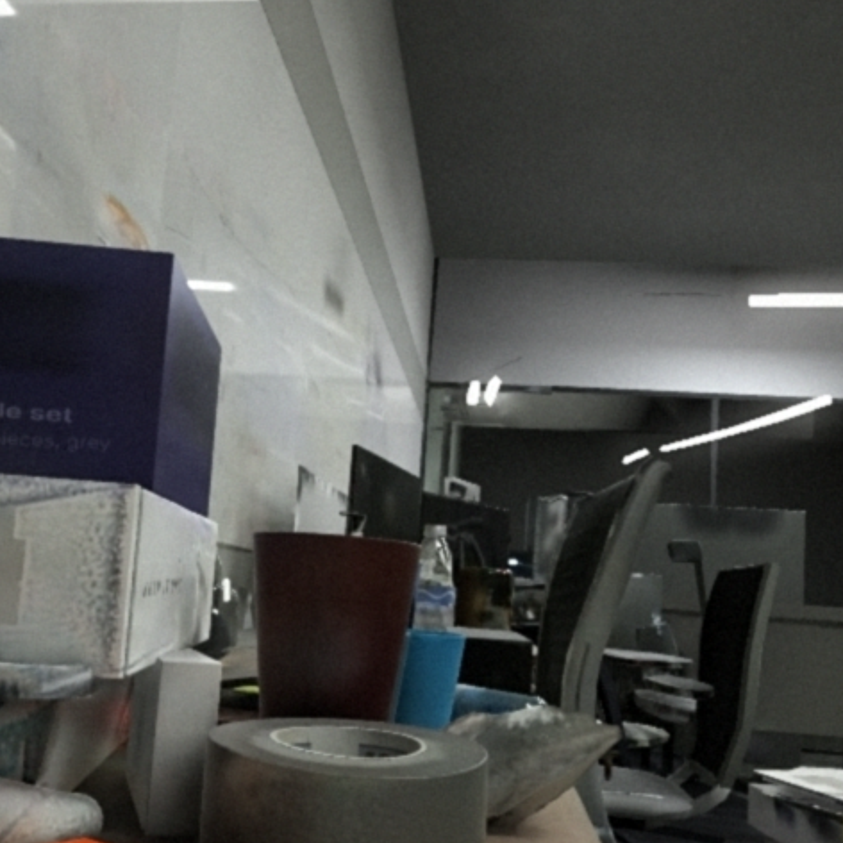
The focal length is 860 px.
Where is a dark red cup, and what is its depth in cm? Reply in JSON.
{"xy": [308, 638], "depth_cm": 41.4}
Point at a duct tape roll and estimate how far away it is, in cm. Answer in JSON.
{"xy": [379, 779], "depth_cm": 29.4}
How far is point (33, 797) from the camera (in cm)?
30.8
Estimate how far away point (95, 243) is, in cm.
122.1
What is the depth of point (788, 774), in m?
1.063
